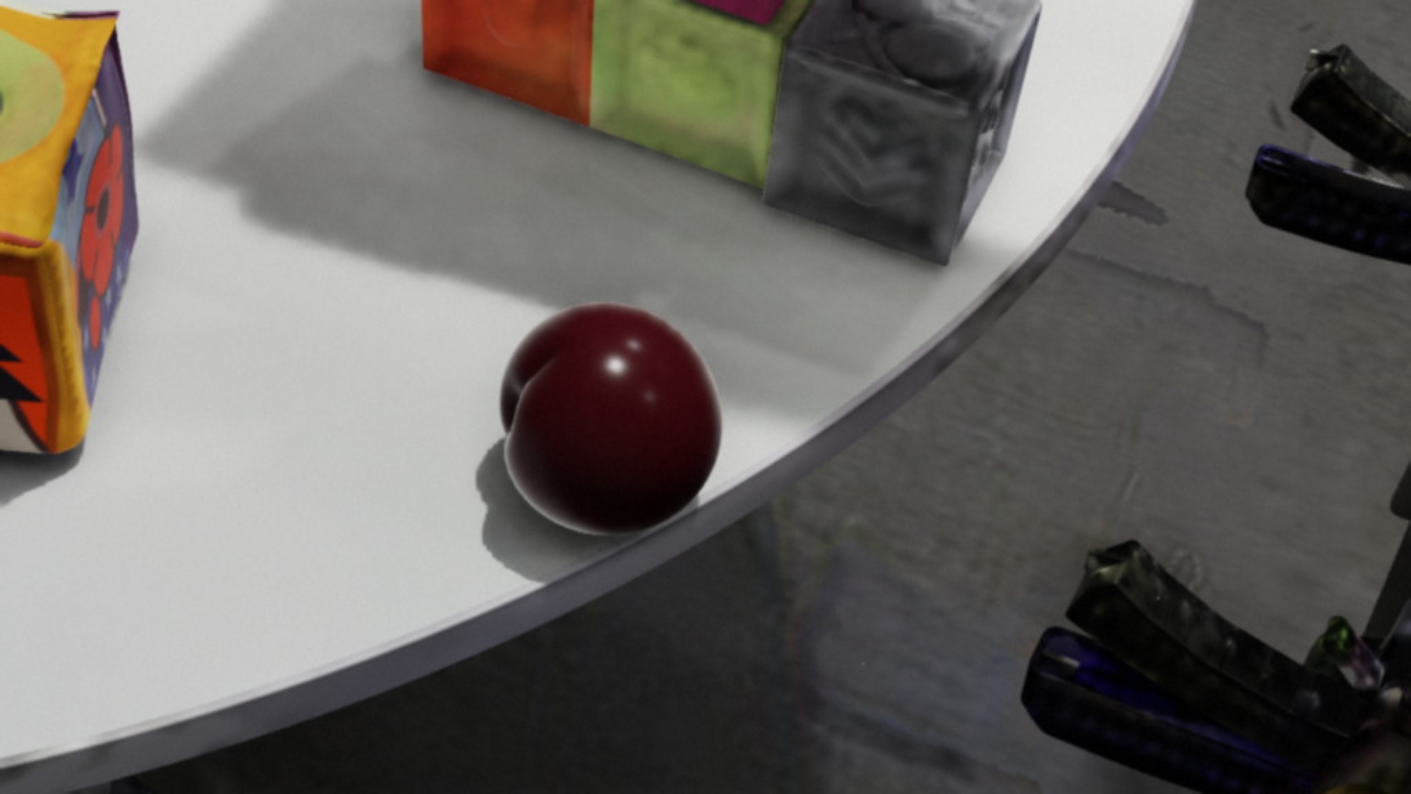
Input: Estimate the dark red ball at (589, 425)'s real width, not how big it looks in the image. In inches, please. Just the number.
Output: 2.0
